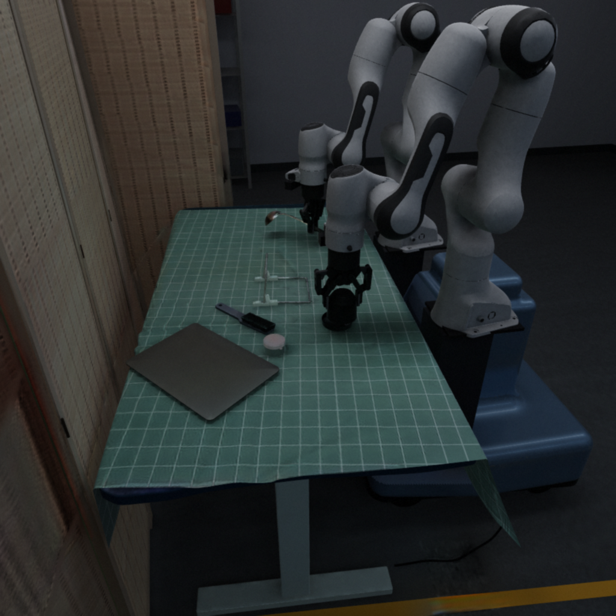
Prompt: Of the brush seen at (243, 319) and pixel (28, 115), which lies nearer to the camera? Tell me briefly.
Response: Pixel (28, 115) is closer to the camera.

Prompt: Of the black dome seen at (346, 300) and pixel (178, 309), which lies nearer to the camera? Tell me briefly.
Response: The black dome seen at (346, 300) is closer to the camera.

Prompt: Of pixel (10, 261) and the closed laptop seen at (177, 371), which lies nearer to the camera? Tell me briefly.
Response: Pixel (10, 261) is closer to the camera.

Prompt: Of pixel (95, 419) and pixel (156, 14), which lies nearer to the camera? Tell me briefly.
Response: Pixel (95, 419) is closer to the camera.

